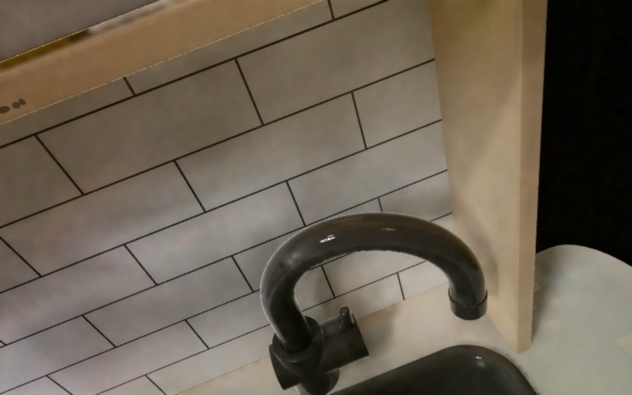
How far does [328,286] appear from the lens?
302 mm

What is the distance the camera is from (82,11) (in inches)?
3.68

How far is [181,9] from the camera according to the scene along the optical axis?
0.091 m

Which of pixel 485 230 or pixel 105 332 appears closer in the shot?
pixel 485 230

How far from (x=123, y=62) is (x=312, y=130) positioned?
14.1 cm

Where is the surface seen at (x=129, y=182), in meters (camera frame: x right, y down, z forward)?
(-0.096, -0.008, 0.220)

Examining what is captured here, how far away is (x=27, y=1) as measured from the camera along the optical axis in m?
0.090

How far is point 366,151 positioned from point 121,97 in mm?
130

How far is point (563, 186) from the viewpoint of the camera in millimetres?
1103

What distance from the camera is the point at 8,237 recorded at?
22.1 cm

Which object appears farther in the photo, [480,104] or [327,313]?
[327,313]

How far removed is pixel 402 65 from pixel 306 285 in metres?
0.159

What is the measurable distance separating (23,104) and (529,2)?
150 mm

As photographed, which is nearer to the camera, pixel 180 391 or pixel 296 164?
pixel 296 164

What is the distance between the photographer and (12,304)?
0.245m

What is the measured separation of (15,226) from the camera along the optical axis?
21.8cm

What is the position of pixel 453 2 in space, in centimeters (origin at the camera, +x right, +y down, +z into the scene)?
(5.9, -8.3, 18.1)
